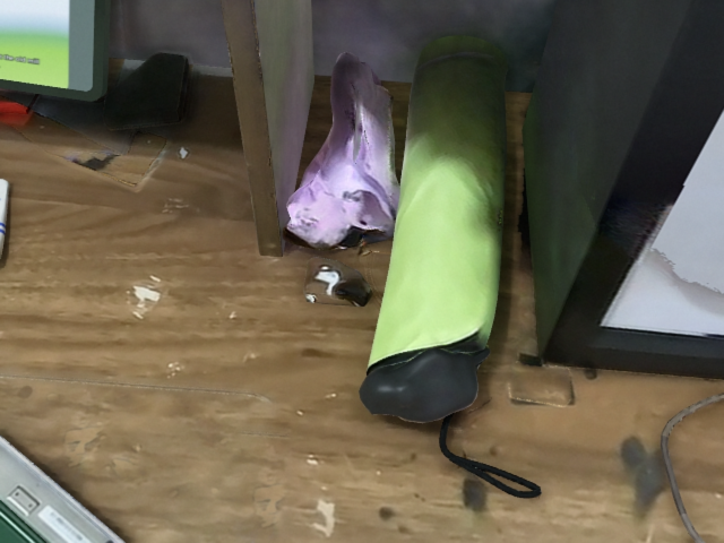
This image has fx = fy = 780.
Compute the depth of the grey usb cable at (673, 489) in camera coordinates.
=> Around 384 mm.
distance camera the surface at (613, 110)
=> Around 318 mm.
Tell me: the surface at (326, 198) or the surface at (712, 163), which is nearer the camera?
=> The surface at (712, 163).
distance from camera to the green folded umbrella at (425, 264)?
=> Around 406 mm.
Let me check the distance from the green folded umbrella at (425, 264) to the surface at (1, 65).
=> Around 316 mm.
